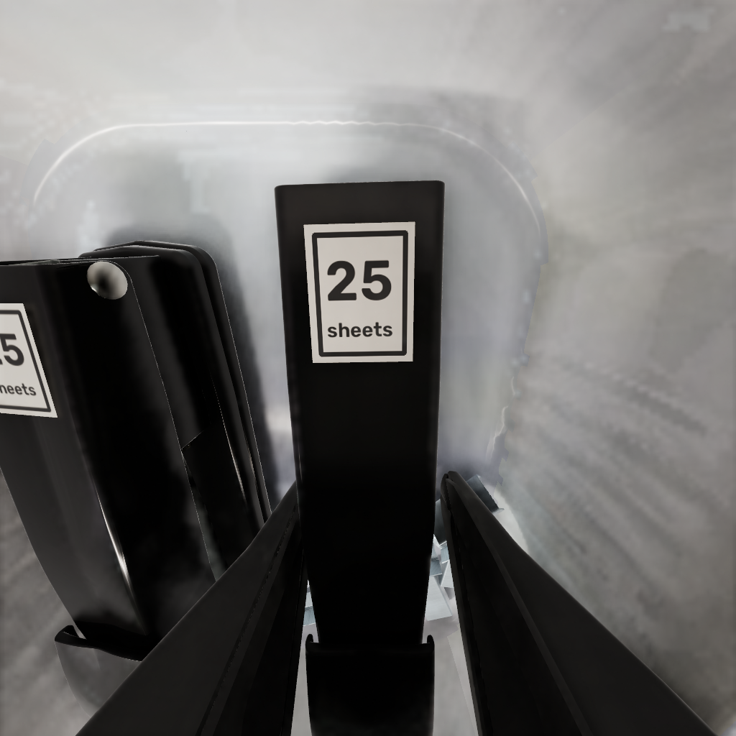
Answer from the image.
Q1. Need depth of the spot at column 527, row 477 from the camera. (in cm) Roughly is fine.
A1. It's roughly 9 cm from the lens.

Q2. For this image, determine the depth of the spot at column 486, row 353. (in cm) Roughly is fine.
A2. About 9 cm.

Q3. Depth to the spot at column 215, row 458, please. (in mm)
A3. About 84 mm from the camera.

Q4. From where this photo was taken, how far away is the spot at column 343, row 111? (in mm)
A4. Somewhere near 62 mm.

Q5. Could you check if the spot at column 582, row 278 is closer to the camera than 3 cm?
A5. no

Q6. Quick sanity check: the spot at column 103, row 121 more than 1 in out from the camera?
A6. yes

